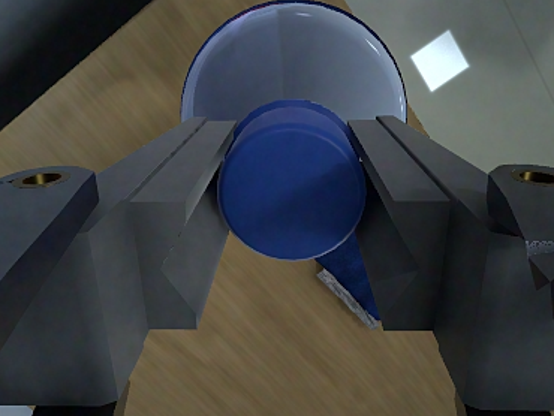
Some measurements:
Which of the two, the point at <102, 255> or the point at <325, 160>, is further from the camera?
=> point at <325, 160>
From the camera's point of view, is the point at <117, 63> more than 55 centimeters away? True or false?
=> false
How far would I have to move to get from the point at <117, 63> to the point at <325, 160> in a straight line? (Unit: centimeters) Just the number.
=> 37.8
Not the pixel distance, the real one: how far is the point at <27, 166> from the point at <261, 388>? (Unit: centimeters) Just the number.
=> 38.8
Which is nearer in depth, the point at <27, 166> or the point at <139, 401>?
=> point at <27, 166>
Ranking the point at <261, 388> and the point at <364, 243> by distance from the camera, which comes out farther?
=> point at <261, 388>
